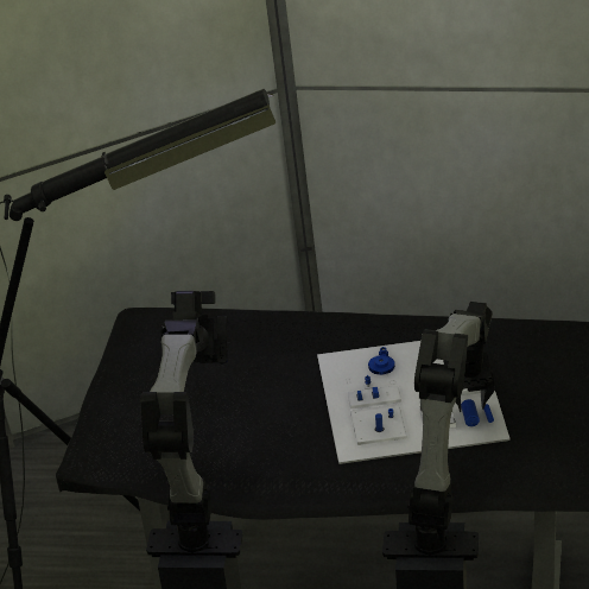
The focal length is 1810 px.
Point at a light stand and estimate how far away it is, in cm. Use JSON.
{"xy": [164, 151], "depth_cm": 364.4}
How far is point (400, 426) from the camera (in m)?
4.042
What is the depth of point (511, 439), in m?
4.007
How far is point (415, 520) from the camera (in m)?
3.724
